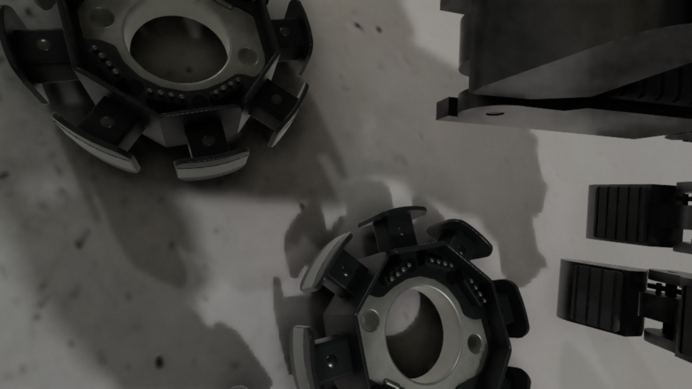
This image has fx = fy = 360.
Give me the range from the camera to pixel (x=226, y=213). Approximately 12.3 centimetres
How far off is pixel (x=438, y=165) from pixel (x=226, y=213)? Approximately 9.4 centimetres
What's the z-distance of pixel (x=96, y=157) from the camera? Approximately 11.2 centimetres
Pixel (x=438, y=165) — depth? Approximately 16.4 centimetres
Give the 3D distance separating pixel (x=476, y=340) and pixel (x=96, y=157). Approximately 14.1 centimetres
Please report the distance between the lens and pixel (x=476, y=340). Approximately 12.9 centimetres
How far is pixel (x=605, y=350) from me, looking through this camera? Approximately 17.5 centimetres
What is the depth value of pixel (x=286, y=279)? Approximately 12.5 centimetres
